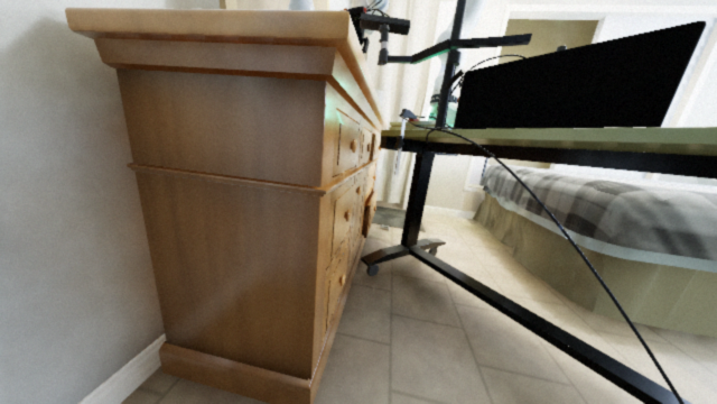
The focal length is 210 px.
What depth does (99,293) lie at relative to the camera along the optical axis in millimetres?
483

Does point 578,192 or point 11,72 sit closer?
point 11,72

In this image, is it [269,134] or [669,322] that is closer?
[269,134]

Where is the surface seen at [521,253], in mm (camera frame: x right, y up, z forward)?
(1150, -360, 1477)

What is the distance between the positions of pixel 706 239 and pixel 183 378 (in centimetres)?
192.5

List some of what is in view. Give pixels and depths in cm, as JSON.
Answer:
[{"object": "wooden furniture", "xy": [336, 205], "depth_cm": 55.0}]

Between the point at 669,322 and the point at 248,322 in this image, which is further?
the point at 669,322

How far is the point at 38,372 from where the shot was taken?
0.409 metres

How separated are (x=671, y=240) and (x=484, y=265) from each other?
0.759m

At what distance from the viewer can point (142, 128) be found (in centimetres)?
45.3

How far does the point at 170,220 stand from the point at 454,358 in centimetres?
98.3

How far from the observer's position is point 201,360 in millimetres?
583

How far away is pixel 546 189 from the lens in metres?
1.240

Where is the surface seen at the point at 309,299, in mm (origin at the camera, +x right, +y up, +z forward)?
(-115, -228, 492)

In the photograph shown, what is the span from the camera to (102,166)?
1.508 ft

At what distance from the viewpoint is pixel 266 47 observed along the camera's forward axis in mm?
349

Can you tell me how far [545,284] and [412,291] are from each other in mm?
870

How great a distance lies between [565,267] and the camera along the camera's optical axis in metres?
1.148
